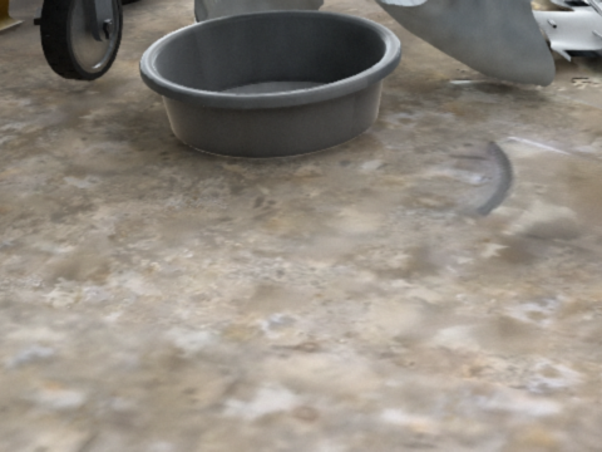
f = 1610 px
how far is it the dark grey basin near (300,97) to the spot at pixel (558,1)
Answer in m. Format: JSON
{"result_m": 0.71}

Of the two, the spot at pixel (406,416) and the spot at pixel (65,53), which one is farther back? Format: JSON
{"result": "spot at pixel (65,53)"}

Between the spot at pixel (82,442) and the spot at pixel (295,131), how far is it? Answer in m. Format: JSON
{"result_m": 0.68}

Find out if the dark grey basin near (300,97) is farther than 1 meter from the camera
Format: JSON
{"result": true}

From this vantage point, how far off is the spot at pixel (210,54)? Answer in m. Format: JSON
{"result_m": 2.31}

Camera distance of the spot at pixel (558,1)? Answer in m. Format: JSON
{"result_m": 2.58}

